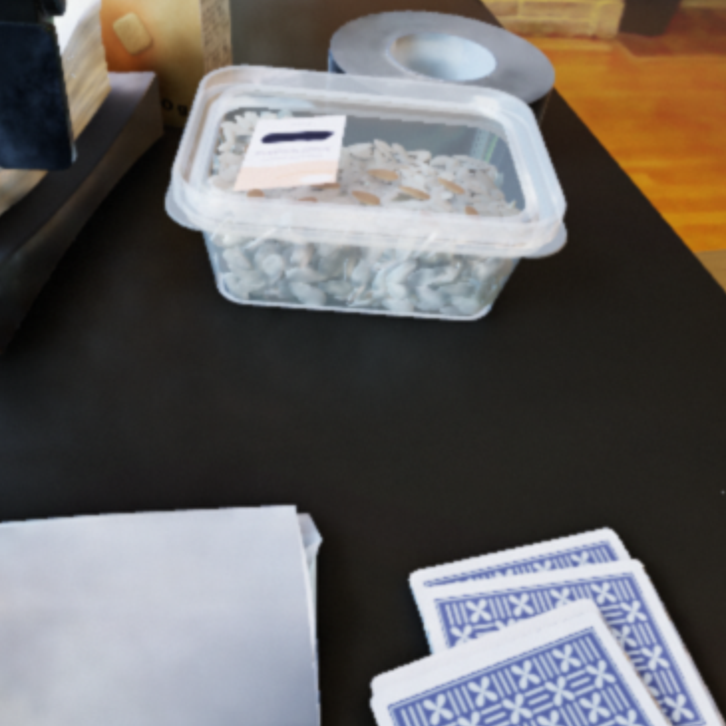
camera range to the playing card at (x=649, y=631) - 9.5 inches.
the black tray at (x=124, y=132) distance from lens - 15.1 inches.
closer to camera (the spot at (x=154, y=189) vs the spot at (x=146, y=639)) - The spot at (x=146, y=639).
